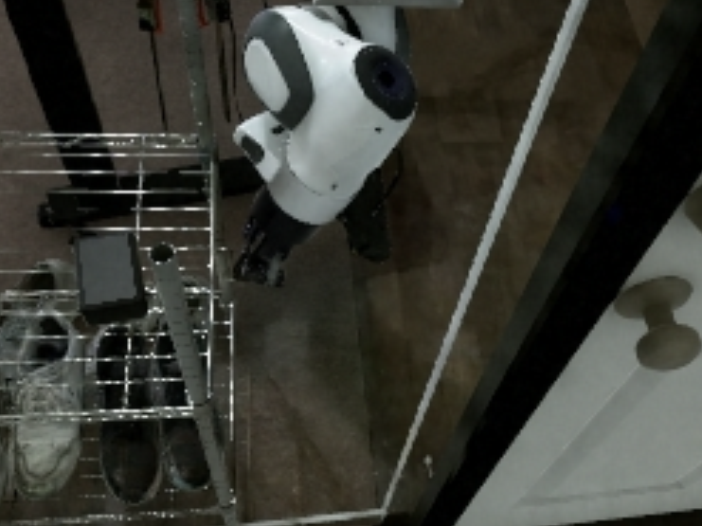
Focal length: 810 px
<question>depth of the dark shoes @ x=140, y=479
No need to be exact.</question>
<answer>The dark shoes @ x=140, y=479 sits about 128 cm away.</answer>
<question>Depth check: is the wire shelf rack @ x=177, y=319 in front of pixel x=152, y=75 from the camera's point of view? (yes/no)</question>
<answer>Yes.</answer>
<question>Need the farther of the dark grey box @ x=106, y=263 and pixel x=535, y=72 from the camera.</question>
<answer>Pixel x=535, y=72.</answer>
